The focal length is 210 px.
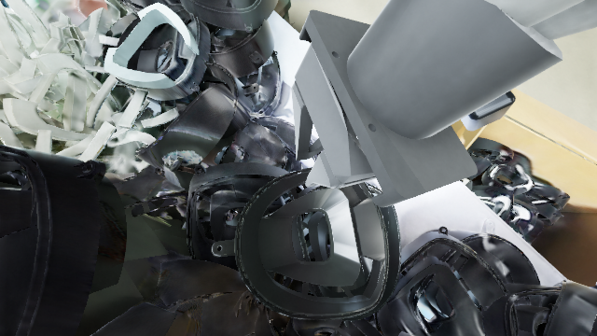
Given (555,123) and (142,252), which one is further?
(555,123)

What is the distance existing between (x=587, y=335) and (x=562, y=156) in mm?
744

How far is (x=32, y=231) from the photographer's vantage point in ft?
0.316

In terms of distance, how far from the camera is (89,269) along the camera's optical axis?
0.108 metres

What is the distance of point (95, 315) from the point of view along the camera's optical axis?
0.439 ft

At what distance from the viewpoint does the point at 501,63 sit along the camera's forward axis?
0.201 ft

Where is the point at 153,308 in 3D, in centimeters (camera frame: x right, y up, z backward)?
(-9.9, -9.6, -14.4)

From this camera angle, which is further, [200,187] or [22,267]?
[200,187]

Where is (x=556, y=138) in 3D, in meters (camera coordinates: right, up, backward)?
(0.749, 0.085, -0.613)

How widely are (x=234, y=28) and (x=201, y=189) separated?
0.223 metres

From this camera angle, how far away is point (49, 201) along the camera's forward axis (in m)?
0.099

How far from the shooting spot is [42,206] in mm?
98

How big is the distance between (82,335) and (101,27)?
42.7 cm

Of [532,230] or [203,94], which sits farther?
[532,230]

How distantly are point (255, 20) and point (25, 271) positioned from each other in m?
0.310

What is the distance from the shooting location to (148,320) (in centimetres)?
13.3

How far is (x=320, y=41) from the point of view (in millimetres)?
100
